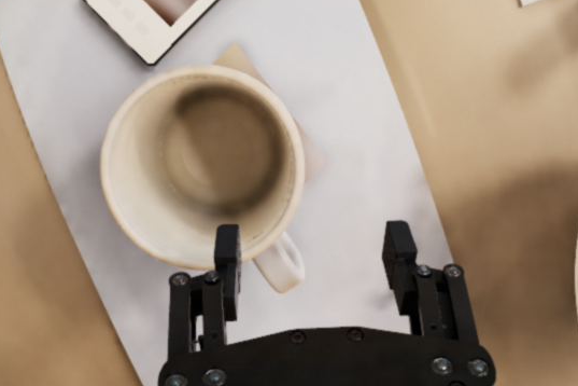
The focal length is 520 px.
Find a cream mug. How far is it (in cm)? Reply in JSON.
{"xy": [206, 152], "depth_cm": 28.0}
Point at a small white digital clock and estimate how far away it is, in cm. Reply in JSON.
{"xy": [143, 12], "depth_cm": 26.8}
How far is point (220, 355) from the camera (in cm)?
13.1
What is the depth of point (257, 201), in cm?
28.2
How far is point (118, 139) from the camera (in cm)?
21.5
